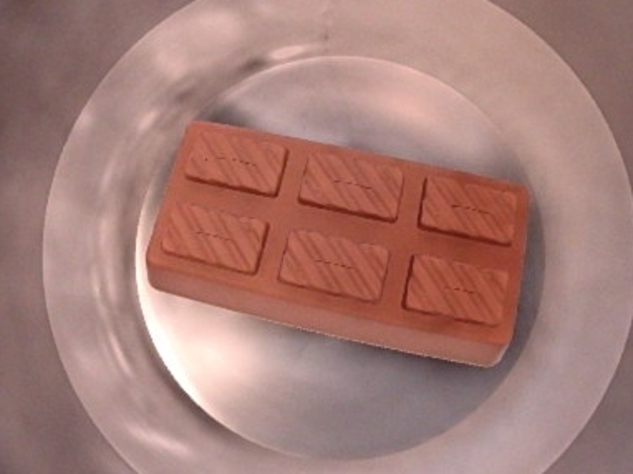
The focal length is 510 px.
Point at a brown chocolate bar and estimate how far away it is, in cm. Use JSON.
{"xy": [420, 282], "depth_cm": 7.6}
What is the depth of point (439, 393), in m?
0.082
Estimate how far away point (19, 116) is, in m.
0.077
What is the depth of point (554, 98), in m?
0.086
